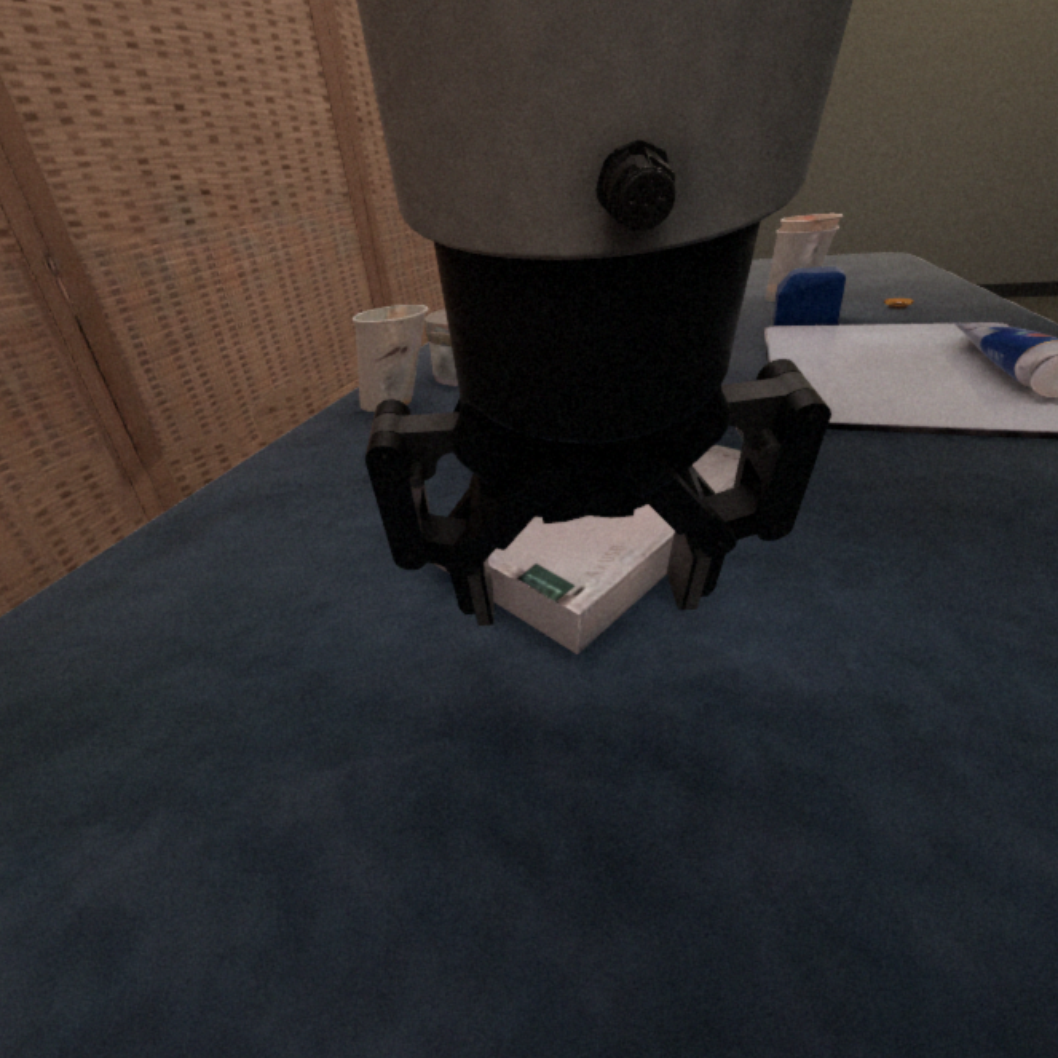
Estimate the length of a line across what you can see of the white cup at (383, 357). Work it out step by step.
Physical span ≈ 5.9 cm
Edge pixels: (357, 360), (419, 355)
Span in pixels = √((419 − 357)² + (360 − 355)²) = 62 px
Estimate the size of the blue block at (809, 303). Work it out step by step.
Physical span ≈ 6.3 cm
Edge pixels: (809, 268), (809, 325)
Span in pixels = 325 − 268 = 57 px
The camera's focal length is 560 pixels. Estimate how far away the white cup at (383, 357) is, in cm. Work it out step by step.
Distance from the camera = focal length × physical span / span in pixels = 560 × 5.9 / 62 = 53.3 cm
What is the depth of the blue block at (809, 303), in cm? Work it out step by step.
Distance from the camera = focal length × physical span / span in pixels = 560 × 6.3 / 57 = 61.9 cm
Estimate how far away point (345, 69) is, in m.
0.901
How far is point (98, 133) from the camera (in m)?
0.672
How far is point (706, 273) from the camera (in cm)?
10.9
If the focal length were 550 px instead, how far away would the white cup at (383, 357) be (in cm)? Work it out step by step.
Distance from the camera = focal length × physical span / span in pixels = 550 × 5.9 / 62 = 52.3 cm
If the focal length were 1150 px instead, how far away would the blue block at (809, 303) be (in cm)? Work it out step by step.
Distance from the camera = focal length × physical span / span in pixels = 1150 × 6.3 / 57 = 127.1 cm
